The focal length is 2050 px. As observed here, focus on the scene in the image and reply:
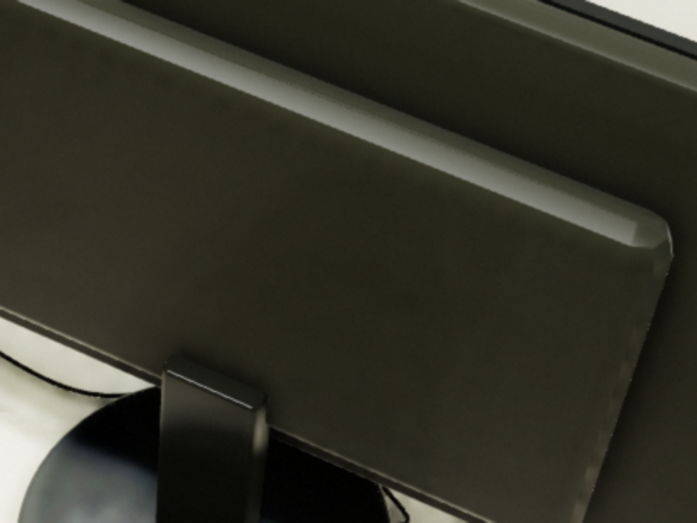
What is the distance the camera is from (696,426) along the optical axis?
0.923 m

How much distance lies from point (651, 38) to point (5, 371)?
52.3cm

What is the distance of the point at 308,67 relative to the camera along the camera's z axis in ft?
2.858

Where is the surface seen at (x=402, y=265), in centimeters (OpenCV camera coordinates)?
(2.4, 0.2, 89.2)

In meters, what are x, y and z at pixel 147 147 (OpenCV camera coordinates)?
(-0.090, -0.051, 0.911)

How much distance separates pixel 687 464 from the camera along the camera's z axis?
944mm

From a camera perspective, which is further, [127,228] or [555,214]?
[127,228]

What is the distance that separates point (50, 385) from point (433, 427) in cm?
31.0

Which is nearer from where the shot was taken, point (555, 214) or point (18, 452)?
point (555, 214)

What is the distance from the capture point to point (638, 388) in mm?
923

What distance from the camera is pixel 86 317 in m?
1.023

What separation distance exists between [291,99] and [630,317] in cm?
16.9

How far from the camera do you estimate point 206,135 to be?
88.9 cm

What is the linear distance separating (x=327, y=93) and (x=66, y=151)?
14.3 centimetres

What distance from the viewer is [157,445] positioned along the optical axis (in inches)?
45.21

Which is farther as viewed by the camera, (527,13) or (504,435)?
(504,435)

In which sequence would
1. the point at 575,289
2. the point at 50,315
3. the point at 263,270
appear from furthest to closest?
the point at 50,315, the point at 263,270, the point at 575,289

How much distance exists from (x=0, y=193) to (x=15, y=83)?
8.0 cm

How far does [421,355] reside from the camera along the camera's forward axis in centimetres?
92.9

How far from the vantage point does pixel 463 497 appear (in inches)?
39.01

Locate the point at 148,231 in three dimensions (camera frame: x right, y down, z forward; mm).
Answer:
(-93, -14, 953)

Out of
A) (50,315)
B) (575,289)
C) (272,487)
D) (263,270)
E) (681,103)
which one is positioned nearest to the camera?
(681,103)

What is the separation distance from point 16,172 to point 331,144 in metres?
0.183
